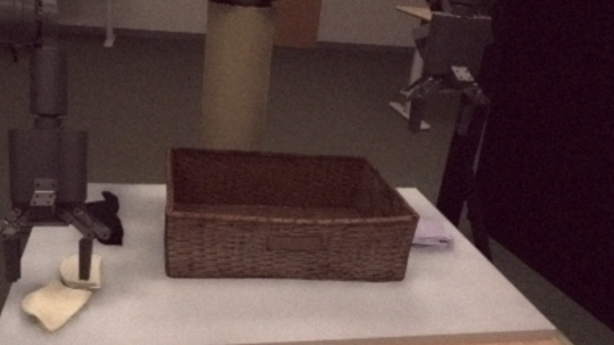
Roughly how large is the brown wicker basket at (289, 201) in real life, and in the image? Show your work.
Physical size ≈ 38.3 cm
Edge pixels: (164, 212), (419, 217)
Size in the image = √((419 - 164)² + (217 - 212)²) = 255 px
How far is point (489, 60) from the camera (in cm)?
212.2
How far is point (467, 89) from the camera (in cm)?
96.1
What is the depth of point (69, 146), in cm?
73.1
